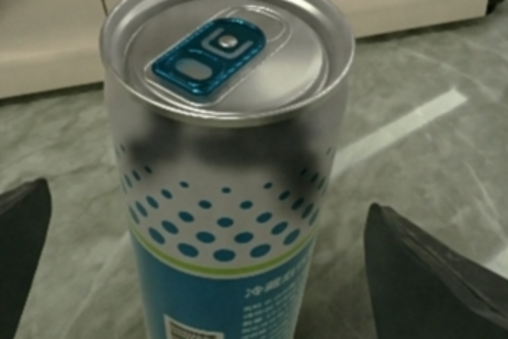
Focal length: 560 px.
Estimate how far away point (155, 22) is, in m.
0.12
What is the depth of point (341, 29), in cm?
11.9
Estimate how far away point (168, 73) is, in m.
0.11
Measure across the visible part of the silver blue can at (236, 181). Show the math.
Actual size ≈ 4.6 cm
Edge pixels: (120, 181), (328, 181)
Size in pixels = 328 - 120 = 208 px
